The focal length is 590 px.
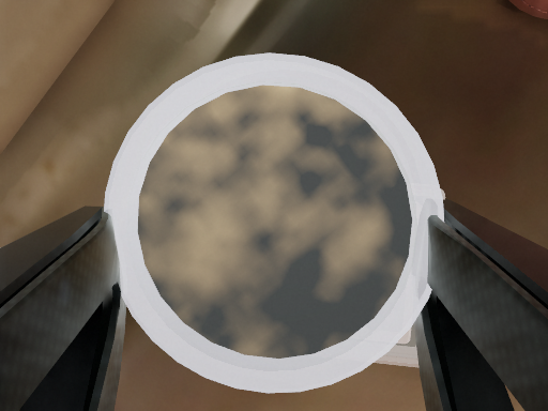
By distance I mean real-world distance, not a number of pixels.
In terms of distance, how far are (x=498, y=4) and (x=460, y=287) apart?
0.152 m

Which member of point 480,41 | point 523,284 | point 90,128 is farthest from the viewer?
point 90,128

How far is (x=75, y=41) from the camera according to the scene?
200 mm

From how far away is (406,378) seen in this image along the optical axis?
0.204 m

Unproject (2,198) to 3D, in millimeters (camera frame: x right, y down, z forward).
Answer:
(-100, -3, 216)

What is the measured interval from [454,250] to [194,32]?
157 mm

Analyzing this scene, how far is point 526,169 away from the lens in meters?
0.191

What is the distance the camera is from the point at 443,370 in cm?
7.6

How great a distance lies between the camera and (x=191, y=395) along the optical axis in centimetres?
21.6

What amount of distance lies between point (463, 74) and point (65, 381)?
0.522 feet

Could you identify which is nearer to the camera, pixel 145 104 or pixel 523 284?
pixel 523 284

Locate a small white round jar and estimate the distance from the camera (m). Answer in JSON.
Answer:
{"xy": [203, 364], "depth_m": 0.079}

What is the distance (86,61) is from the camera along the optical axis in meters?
0.206

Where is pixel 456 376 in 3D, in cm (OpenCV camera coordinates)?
(2.3, 2.1, 7.4)

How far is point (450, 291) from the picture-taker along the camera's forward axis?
0.215 ft

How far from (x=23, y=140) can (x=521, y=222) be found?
175mm

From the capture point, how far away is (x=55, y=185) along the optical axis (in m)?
0.213
